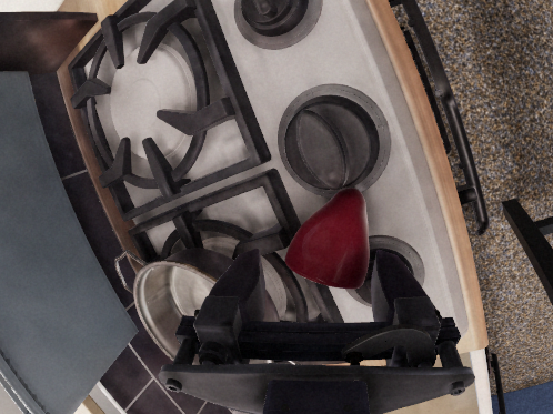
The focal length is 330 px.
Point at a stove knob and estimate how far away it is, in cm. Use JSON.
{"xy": [329, 141], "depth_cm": 14.3}
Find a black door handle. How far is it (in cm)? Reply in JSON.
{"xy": [461, 141], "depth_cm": 20.6}
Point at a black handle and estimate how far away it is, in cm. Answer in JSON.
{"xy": [502, 405], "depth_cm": 44.7}
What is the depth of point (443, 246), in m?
0.170
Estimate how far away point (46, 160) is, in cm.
18.0
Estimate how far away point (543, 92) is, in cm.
55.6
